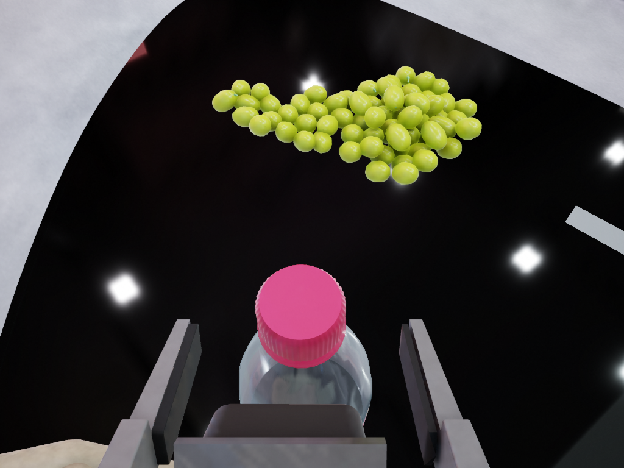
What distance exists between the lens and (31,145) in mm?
1032

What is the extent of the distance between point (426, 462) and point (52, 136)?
1096mm

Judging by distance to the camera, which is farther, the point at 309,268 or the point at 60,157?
the point at 60,157

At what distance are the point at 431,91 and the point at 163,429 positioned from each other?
1.583 ft

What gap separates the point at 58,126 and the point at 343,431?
114.4 cm

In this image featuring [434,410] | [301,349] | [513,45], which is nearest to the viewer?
[434,410]

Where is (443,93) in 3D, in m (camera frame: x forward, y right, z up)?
(0.534, 0.135, 0.145)

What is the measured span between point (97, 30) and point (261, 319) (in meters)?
1.27

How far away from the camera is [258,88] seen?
525 millimetres

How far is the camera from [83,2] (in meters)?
1.29

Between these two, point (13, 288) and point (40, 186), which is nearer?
point (13, 288)

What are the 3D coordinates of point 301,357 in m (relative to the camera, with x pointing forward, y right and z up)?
(0.172, -0.004, -0.041)

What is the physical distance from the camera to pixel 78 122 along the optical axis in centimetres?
106.5

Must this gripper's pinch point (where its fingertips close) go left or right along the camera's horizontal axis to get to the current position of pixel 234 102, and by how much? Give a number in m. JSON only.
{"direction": "left", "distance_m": 0.075}

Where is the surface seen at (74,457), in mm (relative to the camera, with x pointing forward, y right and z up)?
(206, -94, -89)

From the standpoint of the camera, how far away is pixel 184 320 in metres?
0.17

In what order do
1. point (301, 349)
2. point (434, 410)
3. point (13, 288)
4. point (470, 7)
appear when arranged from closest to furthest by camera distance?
point (434, 410) → point (301, 349) → point (13, 288) → point (470, 7)

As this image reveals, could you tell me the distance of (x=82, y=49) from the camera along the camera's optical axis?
3.906ft

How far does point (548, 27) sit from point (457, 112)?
905mm

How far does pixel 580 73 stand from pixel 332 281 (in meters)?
1.18

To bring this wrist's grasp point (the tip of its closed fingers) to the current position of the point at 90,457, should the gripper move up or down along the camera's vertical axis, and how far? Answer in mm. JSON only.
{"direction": "down", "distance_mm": 56}

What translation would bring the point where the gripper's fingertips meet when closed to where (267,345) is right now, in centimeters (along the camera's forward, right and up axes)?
(0.6, -1.1, -0.4)

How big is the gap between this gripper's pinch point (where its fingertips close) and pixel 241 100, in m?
0.40

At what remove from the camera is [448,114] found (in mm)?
514

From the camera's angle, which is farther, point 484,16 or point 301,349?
point 484,16

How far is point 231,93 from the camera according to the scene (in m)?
0.53

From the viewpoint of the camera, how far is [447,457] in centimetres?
12.2
